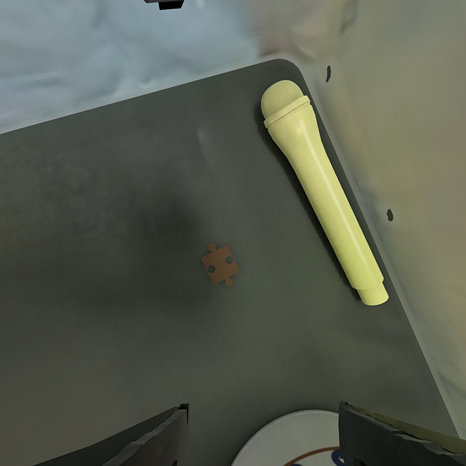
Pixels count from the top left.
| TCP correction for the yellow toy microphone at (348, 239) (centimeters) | right by 9.6; up by 6.7 |
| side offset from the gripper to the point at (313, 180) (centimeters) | right by 6.2 |
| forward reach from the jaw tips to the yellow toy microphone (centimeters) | 14.8 |
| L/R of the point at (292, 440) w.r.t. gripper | right |
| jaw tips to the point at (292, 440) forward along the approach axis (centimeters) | 13.9 |
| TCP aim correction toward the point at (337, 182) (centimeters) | right by 8.5; up by 12.2 |
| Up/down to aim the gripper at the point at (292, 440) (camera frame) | down |
